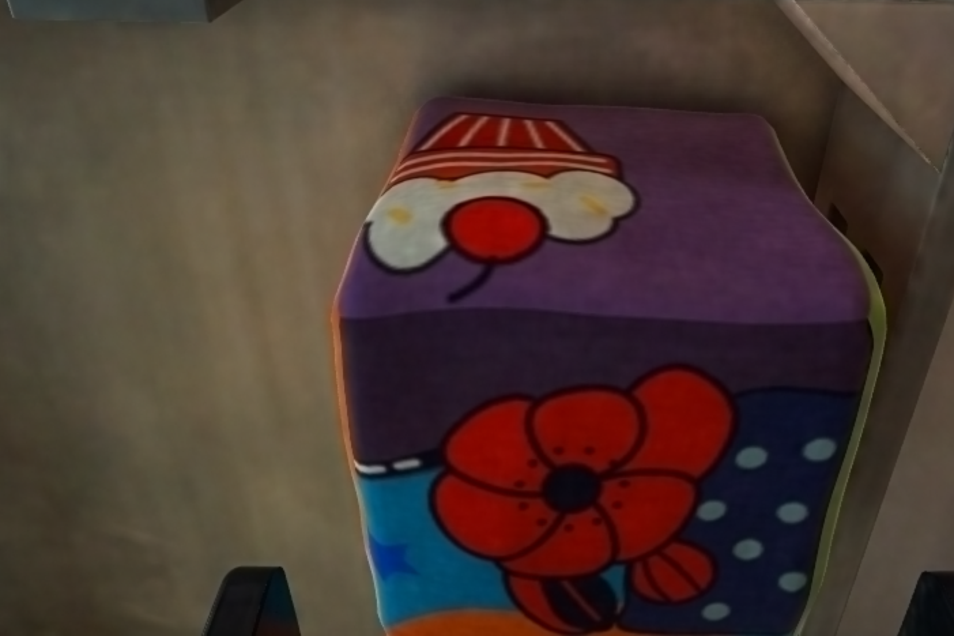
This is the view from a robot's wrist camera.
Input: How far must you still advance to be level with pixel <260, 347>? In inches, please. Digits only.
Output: 3.4
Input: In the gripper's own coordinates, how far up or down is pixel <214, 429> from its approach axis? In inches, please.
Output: down by 2.3
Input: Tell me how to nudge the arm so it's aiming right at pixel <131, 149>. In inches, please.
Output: left by 4.0 and up by 1.1
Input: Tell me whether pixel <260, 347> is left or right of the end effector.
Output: left
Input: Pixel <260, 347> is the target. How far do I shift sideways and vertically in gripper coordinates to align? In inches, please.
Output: left by 3.2 and down by 1.2
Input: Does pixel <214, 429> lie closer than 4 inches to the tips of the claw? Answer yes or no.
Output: No
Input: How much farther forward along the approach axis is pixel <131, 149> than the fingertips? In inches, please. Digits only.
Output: 3.4
